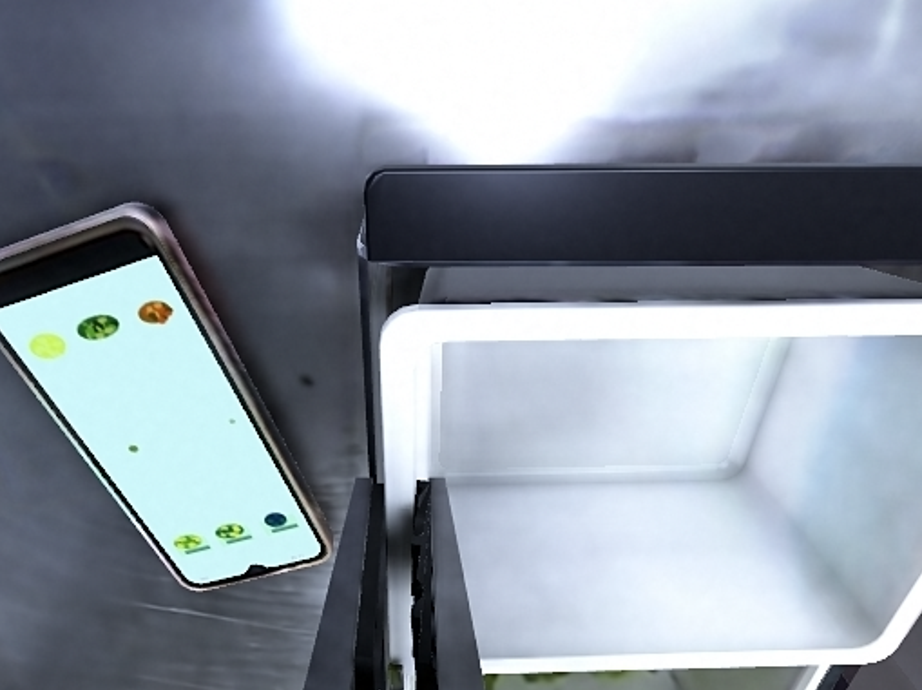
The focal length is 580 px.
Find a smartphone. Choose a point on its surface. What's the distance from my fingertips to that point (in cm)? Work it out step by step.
Where the fingertips would meet: at (400, 516), depth ≈ 13.4 cm
Smartphone: at (182, 440), depth ≈ 22.6 cm
Ahead = object depth - fingertip depth = 22.6 - 13.4 = 9.2 cm
Right of the fingertips ≈ -8.7 cm
Down from the fingertips ≈ -0.8 cm
Straight-line distance = √(ahead² + right² + down²) = √(9.2² + (-8.7)² + (-0.8)²) = 12.7 cm
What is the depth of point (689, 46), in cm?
16.8
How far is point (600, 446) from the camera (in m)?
0.20
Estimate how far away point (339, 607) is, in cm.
9.6
